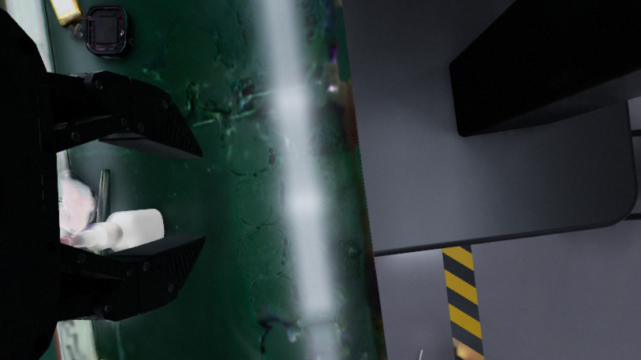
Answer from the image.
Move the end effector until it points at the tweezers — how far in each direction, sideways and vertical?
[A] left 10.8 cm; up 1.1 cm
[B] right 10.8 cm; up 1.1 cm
[A] left 10.8 cm; up 1.1 cm
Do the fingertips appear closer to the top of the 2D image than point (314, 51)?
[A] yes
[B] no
[B] no
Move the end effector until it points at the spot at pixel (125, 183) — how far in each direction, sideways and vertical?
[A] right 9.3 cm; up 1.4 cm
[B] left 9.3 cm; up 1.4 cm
[B] left 9.3 cm; up 1.4 cm
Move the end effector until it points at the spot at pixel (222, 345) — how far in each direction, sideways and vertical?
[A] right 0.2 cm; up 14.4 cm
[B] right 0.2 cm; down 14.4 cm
[B] right 0.2 cm; down 14.4 cm
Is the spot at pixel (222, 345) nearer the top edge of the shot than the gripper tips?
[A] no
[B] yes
[A] no
